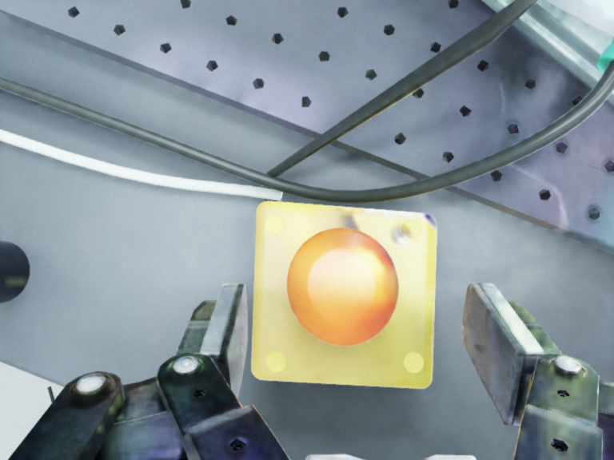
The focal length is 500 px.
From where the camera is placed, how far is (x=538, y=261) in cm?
25.2

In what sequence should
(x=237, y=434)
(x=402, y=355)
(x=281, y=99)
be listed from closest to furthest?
(x=237, y=434)
(x=402, y=355)
(x=281, y=99)

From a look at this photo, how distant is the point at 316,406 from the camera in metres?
0.245

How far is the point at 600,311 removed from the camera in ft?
0.817

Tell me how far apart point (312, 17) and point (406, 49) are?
0.166ft

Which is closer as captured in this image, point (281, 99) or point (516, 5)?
point (516, 5)

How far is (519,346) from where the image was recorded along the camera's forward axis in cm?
11.6

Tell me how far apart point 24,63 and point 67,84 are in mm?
26

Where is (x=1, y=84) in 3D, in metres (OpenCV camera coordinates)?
(-0.152, -0.072, 0.246)

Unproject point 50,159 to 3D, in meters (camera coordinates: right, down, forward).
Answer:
(-0.133, -0.037, 0.258)

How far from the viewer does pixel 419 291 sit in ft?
0.650

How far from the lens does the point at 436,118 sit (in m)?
0.247

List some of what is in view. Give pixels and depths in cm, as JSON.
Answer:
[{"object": "stop button", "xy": [380, 279], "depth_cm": 16.2}]

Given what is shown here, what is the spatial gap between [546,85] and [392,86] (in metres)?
0.109

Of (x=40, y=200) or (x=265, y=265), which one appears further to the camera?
(x=40, y=200)

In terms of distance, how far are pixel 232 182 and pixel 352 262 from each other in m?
0.114

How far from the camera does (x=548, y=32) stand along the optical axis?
0.805 ft

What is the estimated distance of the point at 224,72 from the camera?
0.250 m
